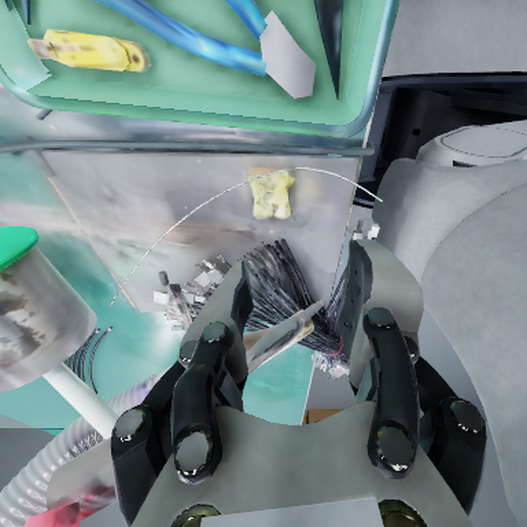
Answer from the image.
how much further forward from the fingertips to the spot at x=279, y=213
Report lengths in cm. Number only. 9
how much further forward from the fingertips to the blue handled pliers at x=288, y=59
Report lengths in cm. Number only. 9
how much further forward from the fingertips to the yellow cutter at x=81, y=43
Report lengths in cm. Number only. 9
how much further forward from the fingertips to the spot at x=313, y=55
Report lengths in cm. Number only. 10
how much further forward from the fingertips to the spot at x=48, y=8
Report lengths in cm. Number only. 11
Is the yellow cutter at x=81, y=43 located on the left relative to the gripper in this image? yes
